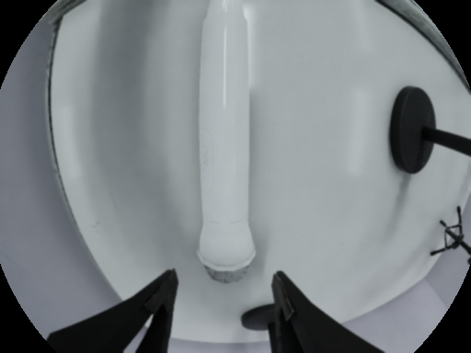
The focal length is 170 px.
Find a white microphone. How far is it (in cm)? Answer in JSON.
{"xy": [216, 133], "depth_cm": 9.8}
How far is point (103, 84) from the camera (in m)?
0.112
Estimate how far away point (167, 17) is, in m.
0.095
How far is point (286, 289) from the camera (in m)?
0.064
